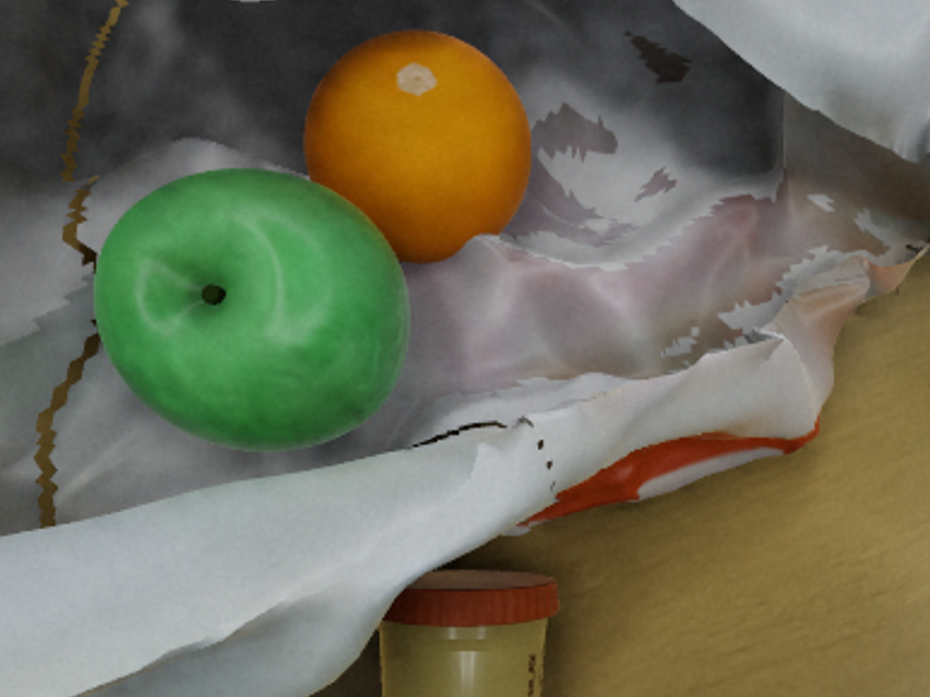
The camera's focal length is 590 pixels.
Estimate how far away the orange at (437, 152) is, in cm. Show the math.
Real span ≈ 7.1 cm
Edge pixels: (336, 60), (511, 220)
Apparent span = √((511 − 336)² + (220 − 60)²) = 237 px
Depth = focal length × real span ÷ apparent span = 590 × 7.1 ÷ 237 = 17.7 cm
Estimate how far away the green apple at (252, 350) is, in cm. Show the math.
Real span ≈ 7.1 cm
Edge pixels: (252, 168), (252, 451)
Apparent span = 451 − 168 = 283 px
Depth = focal length × real span ÷ apparent span = 590 × 7.1 ÷ 283 = 14.8 cm
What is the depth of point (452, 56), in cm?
17.8
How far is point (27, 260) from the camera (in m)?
0.16
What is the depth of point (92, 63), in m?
0.26
